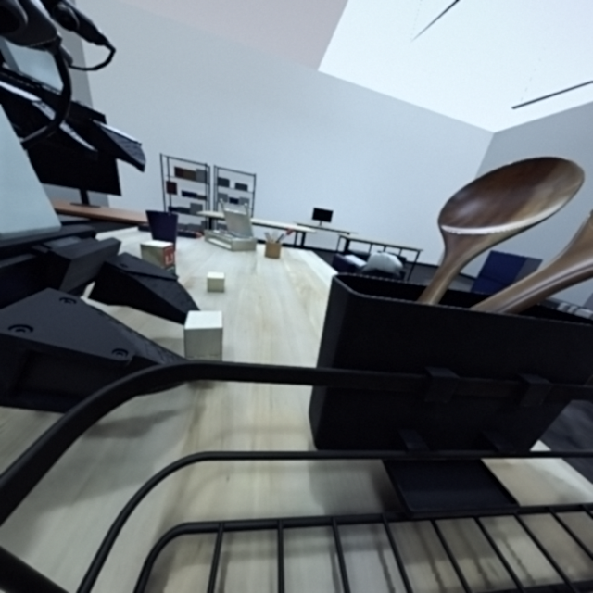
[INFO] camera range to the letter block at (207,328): 169 millimeters.
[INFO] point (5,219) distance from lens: 103 millimeters.
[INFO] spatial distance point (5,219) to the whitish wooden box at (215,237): 747 millimeters.
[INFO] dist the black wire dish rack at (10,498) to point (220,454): 59 millimeters.
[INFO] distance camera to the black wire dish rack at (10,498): 42 millimeters.
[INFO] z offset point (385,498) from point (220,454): 42 millimeters.
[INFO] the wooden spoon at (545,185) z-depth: 133 millimeters.
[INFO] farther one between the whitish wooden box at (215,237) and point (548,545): The whitish wooden box at (215,237).
